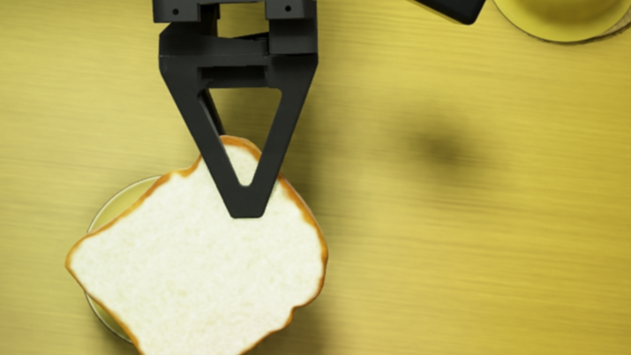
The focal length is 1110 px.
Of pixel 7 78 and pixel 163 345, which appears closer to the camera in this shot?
pixel 163 345

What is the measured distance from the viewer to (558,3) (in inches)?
24.68

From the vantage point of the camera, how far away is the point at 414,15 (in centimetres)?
65.5

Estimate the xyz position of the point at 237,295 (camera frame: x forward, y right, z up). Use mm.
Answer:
(504, -35, -53)

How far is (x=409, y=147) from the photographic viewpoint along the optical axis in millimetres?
630

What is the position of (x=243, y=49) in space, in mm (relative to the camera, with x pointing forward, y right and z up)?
(466, -30, 54)

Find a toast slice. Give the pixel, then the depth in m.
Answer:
(176, 275), 0.503 m

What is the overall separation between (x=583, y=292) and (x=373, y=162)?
136 mm

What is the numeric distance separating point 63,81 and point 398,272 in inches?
8.58

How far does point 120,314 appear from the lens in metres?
0.506

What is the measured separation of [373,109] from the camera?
0.636 meters

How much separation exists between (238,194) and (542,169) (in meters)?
0.213

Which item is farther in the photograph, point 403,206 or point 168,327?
point 403,206

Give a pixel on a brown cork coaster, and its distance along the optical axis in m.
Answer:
(630,14), 0.657 m

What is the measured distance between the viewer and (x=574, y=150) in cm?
63.5

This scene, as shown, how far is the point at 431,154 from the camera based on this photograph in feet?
2.065

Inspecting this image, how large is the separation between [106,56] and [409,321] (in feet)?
0.749

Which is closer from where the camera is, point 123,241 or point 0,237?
point 123,241

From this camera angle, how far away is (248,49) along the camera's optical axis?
466 millimetres
